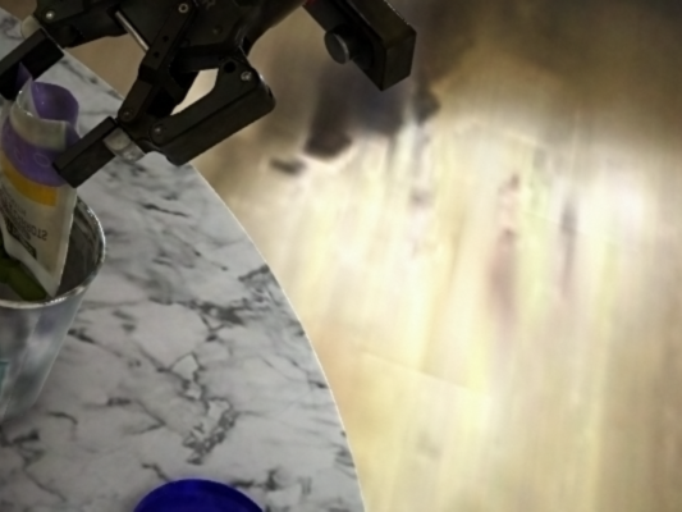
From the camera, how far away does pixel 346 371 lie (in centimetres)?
202.0

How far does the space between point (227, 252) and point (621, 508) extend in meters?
1.094

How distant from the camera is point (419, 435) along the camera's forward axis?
1986 millimetres

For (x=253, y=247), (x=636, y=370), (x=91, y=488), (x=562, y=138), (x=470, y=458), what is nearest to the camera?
(x=91, y=488)

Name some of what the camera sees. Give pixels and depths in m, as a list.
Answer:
- fruit puree package [27, 182]: 0.789 m

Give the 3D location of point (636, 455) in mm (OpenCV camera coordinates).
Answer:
(384, 258, 2076)

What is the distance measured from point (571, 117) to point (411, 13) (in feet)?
1.010

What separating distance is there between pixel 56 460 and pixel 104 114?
29.2cm

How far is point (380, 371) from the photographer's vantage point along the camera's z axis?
2.038 m

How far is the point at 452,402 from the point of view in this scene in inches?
80.30

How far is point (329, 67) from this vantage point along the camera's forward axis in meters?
2.418

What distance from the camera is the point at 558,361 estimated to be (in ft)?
7.042

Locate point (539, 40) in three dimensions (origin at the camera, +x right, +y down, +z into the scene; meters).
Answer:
(0.326, -0.355, 2.631)

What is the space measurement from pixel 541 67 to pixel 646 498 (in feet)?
2.715

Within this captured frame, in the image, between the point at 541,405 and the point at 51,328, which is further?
the point at 541,405

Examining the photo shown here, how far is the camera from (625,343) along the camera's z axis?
2.209m

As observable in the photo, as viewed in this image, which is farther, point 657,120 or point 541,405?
point 657,120

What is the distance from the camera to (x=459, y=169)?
7.712ft
